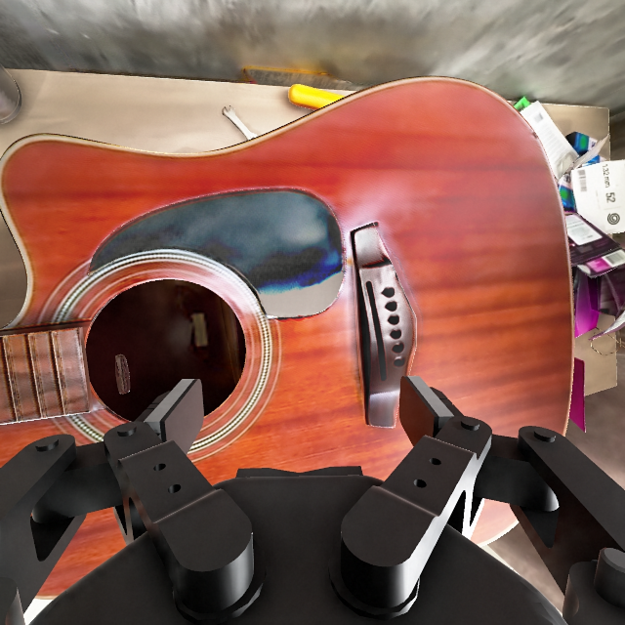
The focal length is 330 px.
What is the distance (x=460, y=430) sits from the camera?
0.097m

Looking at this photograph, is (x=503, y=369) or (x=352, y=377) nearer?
(x=352, y=377)

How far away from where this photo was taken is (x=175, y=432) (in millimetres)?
113

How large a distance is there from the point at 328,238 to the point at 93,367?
24.2 centimetres

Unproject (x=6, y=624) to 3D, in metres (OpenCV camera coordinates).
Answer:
(-0.051, 0.052, 0.055)

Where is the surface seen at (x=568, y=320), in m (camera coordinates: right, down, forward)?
(0.239, 0.008, 0.309)

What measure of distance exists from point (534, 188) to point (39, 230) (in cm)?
37.9

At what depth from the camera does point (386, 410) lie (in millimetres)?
262

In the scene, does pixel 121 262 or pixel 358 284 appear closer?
pixel 121 262

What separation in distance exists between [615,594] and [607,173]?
1.990 ft

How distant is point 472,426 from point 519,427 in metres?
0.256

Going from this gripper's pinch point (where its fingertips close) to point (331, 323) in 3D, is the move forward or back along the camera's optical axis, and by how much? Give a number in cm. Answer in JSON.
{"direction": "forward", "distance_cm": 10.4}

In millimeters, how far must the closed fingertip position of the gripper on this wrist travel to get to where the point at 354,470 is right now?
69

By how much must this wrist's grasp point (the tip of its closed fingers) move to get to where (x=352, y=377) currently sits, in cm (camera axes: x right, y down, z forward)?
(3.6, 1.5, 10.9)

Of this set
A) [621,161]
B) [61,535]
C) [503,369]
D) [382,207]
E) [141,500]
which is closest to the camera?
[141,500]

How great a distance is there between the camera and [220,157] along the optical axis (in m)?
0.229

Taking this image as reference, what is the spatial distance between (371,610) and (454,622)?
0.47 inches

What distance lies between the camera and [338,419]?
25.7cm

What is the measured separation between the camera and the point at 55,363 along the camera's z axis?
0.201 m

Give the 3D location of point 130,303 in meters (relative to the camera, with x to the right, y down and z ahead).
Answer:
(-0.168, -0.009, 0.306)

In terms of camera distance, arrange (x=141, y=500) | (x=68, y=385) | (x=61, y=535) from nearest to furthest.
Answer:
(x=141, y=500), (x=61, y=535), (x=68, y=385)

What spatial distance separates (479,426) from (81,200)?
0.246 meters

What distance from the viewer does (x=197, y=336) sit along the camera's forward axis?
32.2cm

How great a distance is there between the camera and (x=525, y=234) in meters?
0.293

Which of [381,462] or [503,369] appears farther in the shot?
[503,369]

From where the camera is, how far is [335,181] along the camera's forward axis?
249 millimetres

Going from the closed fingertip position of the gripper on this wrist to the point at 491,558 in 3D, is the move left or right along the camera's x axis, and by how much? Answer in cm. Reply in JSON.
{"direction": "right", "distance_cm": 3.7}
